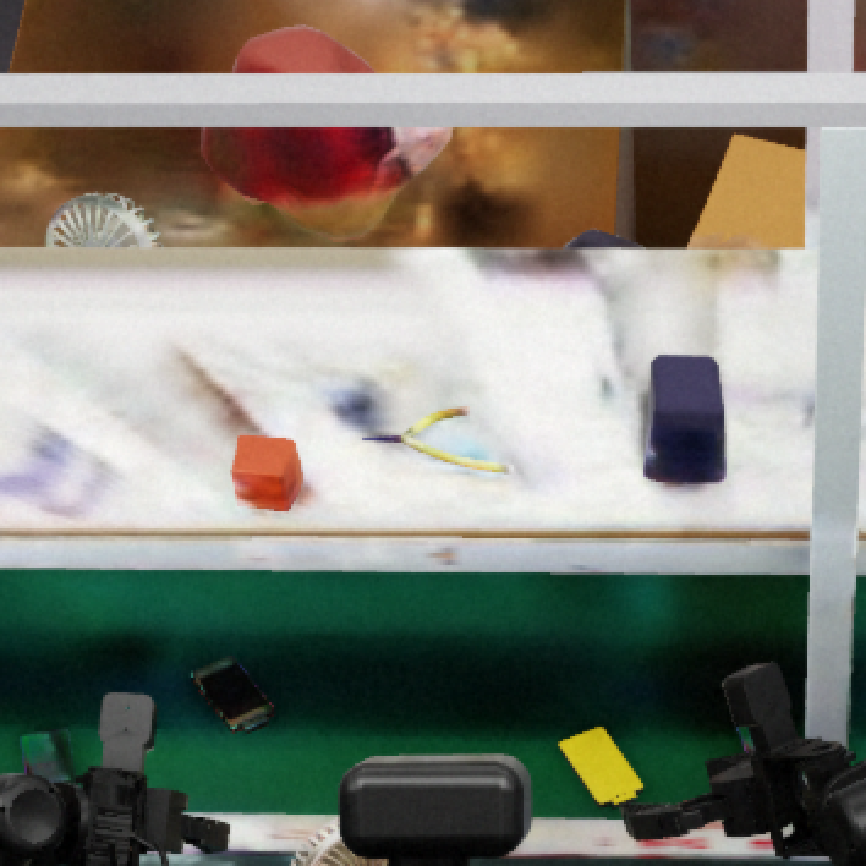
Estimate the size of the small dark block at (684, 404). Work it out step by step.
Actual span ~ 12.0 cm
Endpoints: (684, 354), (684, 484)
Span in pixels = 484 - 354 = 130 px
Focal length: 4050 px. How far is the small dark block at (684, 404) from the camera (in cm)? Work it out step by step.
Distance from the camera = focal length * actual span / span in pixels = 4050 * 12.0 / 130 = 373.8 cm
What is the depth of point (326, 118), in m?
3.36
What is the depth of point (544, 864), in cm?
396.0
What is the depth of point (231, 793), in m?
4.04
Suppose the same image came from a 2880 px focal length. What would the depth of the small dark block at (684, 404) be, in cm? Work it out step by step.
Distance from the camera = focal length * actual span / span in pixels = 2880 * 12.0 / 130 = 265.8 cm
